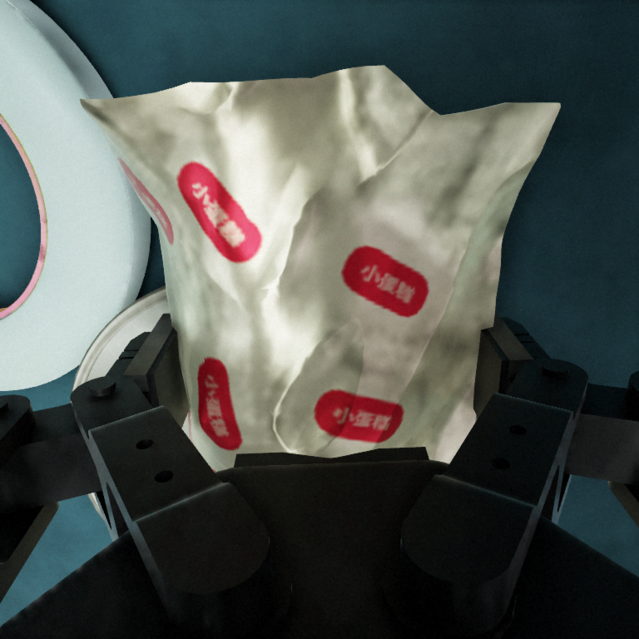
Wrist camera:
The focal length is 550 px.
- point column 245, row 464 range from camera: 0.09m
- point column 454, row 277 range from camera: 0.12m
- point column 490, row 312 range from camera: 0.13m
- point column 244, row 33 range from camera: 0.14m
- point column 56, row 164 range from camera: 0.15m
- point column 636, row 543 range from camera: 0.19m
